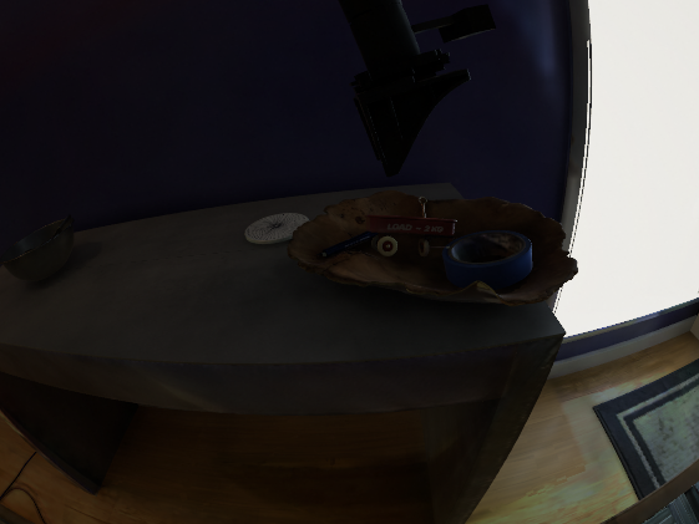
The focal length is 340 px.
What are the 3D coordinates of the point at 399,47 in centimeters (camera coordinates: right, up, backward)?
(4.7, 19.5, -26.1)

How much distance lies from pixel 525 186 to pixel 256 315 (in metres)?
0.655

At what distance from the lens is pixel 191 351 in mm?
293

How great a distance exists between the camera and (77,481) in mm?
658

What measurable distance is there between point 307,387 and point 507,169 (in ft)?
2.066

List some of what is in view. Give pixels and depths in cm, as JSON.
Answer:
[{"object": "metal bowl", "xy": [34, 265], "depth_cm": 42.2}, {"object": "blue tape roll", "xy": [518, 268], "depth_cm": 28.7}, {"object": "white round coaster", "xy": [267, 232], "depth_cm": 50.1}, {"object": "red wagon", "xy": [406, 224], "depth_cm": 35.0}]

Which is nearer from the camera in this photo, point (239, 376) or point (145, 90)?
point (239, 376)

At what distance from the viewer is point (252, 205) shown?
643 mm

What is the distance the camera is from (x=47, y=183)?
636 millimetres

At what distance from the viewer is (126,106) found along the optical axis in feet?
1.863

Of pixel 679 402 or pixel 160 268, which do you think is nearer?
pixel 160 268

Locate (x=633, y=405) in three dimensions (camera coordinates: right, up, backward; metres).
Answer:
(1.013, -0.511, -0.818)

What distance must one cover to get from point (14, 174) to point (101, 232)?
1.396 feet

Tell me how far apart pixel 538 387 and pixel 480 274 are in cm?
14.7

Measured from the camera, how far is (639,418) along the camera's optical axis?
0.764 meters

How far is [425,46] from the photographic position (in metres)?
0.542

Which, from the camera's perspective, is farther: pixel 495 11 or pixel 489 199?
pixel 495 11

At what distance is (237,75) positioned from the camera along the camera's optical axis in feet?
1.839
